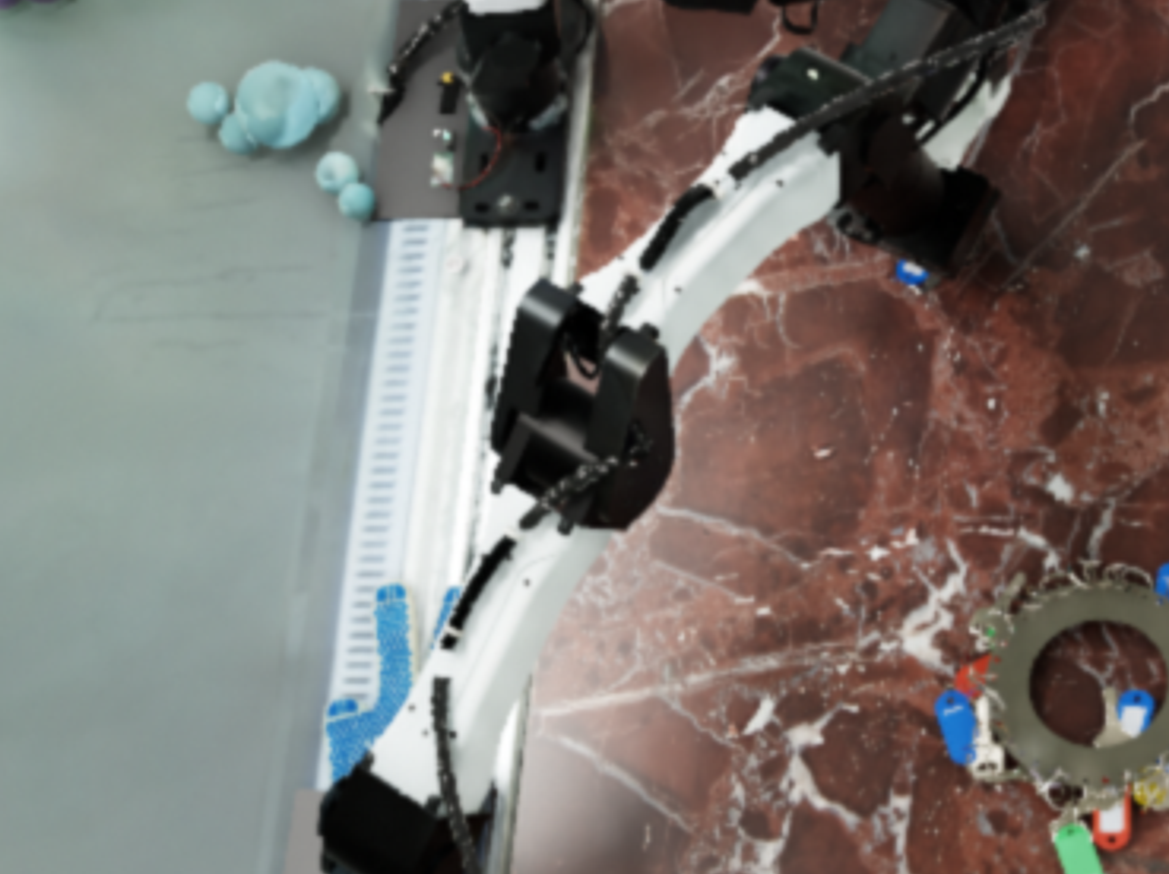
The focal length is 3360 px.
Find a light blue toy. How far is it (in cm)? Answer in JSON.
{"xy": [264, 99], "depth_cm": 231.0}
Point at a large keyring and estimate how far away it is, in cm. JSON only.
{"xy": [1157, 764], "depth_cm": 205.8}
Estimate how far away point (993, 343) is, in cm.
219.6
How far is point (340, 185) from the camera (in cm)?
232.0
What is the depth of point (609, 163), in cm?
231.1
